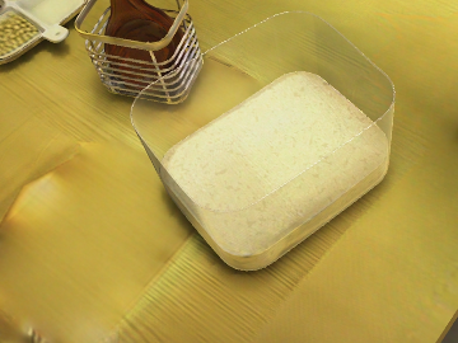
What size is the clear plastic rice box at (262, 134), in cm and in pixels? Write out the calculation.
Actual span ≈ 20.9 cm
Endpoints: (174, 201), (366, 57)
Apparent span = √((366 − 174)² + (201 − 57)²) = 240 px
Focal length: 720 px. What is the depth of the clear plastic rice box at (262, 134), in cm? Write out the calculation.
Distance from the camera = focal length × actual span / apparent span = 720 × 20.9 / 240 = 62.7 cm
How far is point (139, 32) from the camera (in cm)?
74.4
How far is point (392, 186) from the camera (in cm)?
68.2
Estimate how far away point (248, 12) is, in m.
0.833
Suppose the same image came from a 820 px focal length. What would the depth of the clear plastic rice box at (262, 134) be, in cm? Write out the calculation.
Distance from the camera = focal length × actual span / apparent span = 820 × 20.9 / 240 = 71.4 cm
